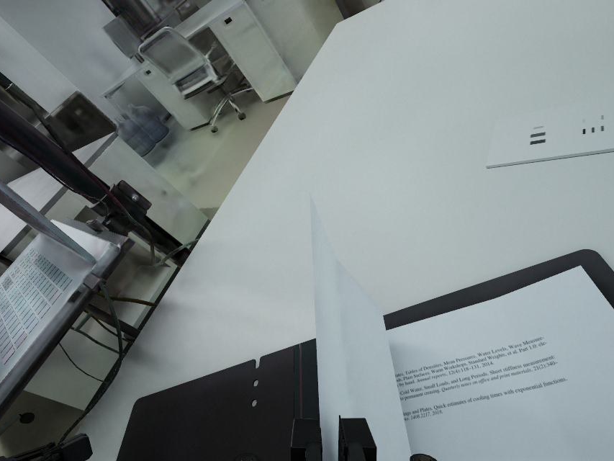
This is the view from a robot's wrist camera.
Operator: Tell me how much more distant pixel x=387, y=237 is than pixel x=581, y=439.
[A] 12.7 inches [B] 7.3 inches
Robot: B
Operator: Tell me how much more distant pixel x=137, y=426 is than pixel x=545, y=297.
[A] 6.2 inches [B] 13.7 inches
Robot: A
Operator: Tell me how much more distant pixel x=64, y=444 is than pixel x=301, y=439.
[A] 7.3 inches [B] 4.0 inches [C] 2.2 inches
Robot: A
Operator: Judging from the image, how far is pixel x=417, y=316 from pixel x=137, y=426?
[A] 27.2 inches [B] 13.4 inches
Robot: B
